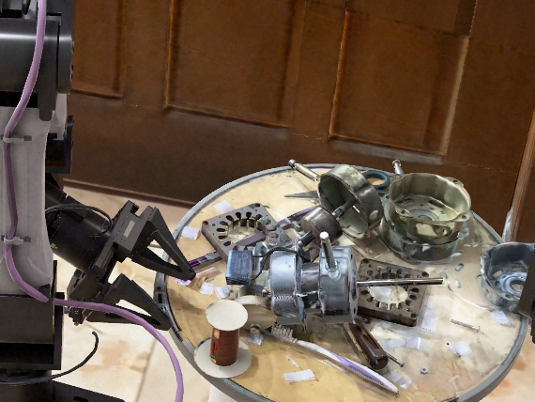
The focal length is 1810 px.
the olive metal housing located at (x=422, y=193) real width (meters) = 0.09
